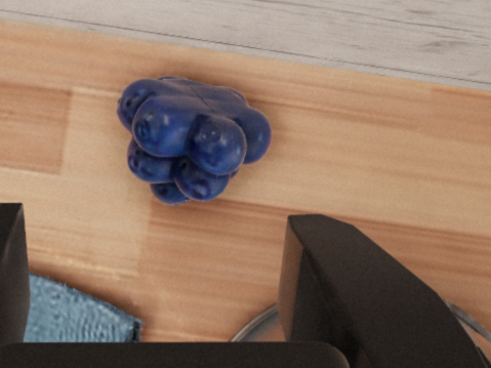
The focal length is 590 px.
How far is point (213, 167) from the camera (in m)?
0.162
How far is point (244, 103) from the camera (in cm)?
17.9
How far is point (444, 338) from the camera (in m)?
0.074
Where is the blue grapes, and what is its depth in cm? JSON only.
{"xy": [198, 150], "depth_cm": 16.1}
